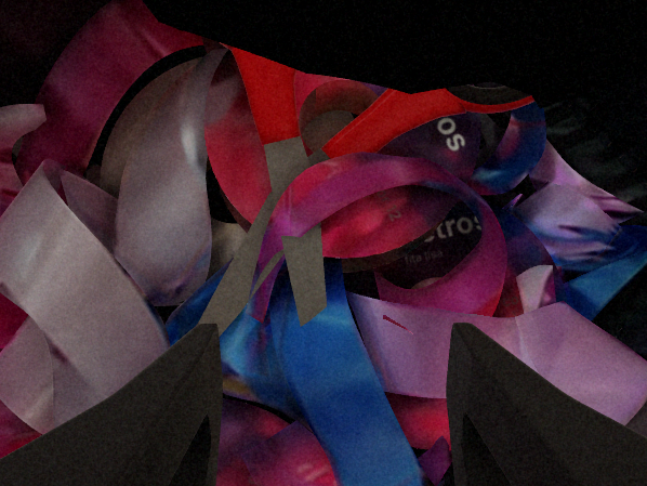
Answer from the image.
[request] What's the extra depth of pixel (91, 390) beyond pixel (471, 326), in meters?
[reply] Looks like 0.160 m.
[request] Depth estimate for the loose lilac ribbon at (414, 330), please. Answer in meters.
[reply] Its depth is about 0.309 m.
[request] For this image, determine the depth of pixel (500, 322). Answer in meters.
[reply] The camera is 0.308 m from pixel (500, 322).
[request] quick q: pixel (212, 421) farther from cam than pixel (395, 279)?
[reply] No
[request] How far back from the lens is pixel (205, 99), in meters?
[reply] Around 0.322 m.
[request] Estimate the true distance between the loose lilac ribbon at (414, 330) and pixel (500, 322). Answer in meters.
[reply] Approximately 0.032 m.
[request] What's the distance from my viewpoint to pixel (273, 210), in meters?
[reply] 0.303 m from the camera.
